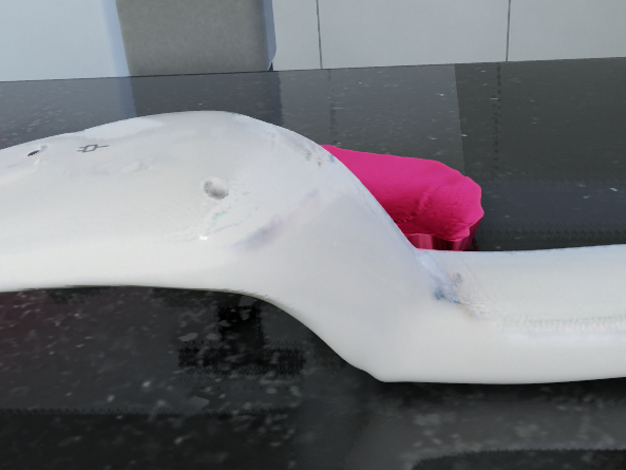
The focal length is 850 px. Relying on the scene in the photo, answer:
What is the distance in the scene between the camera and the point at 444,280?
15.51 inches

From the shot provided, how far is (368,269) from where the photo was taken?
36.0cm

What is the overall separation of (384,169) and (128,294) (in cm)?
19.8

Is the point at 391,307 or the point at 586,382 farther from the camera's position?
the point at 586,382

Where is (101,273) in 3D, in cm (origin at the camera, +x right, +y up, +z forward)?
(-8.3, -1.5, 32.9)

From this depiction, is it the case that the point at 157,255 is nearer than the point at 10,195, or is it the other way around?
the point at 157,255

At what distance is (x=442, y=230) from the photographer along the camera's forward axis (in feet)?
1.619

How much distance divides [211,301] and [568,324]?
200 millimetres

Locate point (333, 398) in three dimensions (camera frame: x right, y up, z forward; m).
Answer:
(0.010, -0.078, 0.402)

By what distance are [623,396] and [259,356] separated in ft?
0.577

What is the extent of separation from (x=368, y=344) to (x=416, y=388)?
0.047 m

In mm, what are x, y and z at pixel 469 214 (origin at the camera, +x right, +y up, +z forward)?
(93, 12, 506)

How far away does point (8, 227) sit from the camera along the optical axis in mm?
343

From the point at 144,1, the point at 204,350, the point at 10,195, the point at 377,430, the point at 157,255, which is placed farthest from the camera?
the point at 144,1

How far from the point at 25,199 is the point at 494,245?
11.12 inches

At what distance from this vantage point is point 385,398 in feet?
1.310

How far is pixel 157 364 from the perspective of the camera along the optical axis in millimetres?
434

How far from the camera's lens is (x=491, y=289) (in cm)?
39.0

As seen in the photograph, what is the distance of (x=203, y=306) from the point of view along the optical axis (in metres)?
0.478

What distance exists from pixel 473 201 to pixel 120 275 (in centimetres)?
26.1

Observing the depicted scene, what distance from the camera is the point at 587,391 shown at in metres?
0.395

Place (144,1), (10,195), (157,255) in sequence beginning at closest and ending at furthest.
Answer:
(157,255) → (10,195) → (144,1)

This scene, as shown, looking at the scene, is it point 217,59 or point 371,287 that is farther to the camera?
point 217,59
